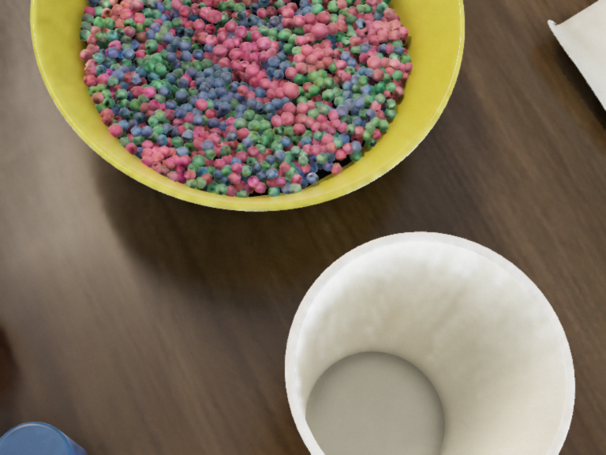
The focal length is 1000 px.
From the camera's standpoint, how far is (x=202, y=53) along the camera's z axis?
43.7cm

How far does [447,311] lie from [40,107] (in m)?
0.212

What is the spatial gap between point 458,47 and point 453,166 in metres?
0.072

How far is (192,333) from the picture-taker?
429 millimetres

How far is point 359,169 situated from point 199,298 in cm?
9.0

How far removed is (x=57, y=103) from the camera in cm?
38.6

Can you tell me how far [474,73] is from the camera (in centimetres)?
48.0

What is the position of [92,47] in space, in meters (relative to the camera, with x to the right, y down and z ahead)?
(-0.090, -0.076, 0.427)

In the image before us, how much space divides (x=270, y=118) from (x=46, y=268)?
0.116 metres

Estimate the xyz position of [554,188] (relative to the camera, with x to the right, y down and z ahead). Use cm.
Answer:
(11.6, -1.8, 46.4)

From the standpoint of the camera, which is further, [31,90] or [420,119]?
[31,90]

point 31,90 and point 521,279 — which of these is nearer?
point 521,279

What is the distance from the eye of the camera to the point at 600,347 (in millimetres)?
441

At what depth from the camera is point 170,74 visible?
431 mm

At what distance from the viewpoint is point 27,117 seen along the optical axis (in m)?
0.454

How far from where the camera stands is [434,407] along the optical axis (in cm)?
42.2

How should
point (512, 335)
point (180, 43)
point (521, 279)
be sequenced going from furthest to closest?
point (180, 43) → point (512, 335) → point (521, 279)
